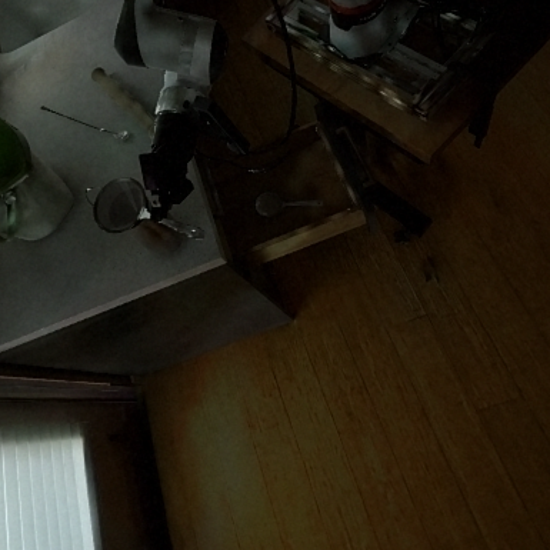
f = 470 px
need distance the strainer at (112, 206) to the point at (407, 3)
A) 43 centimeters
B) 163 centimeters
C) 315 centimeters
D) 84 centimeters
D
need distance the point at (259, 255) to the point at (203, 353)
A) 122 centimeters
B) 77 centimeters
B
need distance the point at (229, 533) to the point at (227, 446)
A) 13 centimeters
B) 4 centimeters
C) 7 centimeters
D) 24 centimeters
D
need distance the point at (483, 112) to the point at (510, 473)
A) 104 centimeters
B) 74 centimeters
A
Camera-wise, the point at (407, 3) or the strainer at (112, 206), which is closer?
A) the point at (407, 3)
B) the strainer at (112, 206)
B
